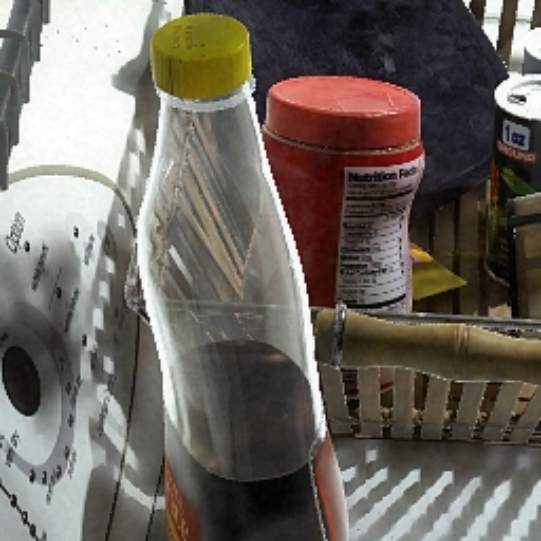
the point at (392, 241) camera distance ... 45.2 in
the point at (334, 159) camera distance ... 44.2 in
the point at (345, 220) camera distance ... 44.6 in
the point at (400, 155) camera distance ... 44.6 in
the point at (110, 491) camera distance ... 43.1 in
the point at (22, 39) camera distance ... 32.8 in
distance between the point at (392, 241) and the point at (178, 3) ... 10.6 in
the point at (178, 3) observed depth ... 53.8 in
